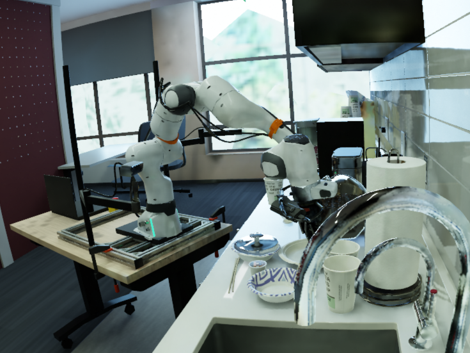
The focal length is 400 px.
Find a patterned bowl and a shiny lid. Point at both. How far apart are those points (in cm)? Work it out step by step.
Patterned bowl: at (276, 286), depth ≈ 101.7 cm
Shiny lid: at (249, 245), depth ≈ 117.0 cm
Offset across the image ≈ 11.4 cm
Depth offset = 117.0 − 101.7 = 15.3 cm
Distance = √(offset across the image² + depth offset²) = √(11.4² + 15.3²) = 19.1 cm
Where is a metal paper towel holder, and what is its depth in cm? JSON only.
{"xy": [378, 291], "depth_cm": 86.9}
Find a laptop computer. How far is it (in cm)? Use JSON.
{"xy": [66, 203], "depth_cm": 204.0}
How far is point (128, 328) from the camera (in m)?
2.326
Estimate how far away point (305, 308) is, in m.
0.451
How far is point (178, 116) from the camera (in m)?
1.382
